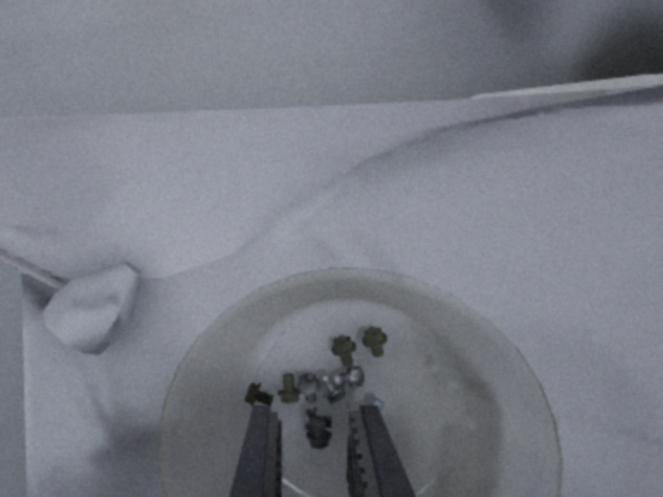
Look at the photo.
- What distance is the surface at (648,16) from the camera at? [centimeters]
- 17.4 cm
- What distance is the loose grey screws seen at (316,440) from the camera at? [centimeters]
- 12.7 cm
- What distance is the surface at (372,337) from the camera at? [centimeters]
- 13.1 cm
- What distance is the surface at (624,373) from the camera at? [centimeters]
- 14.3 cm
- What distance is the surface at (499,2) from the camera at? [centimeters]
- 17.5 cm
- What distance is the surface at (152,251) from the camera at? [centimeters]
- 13.5 cm
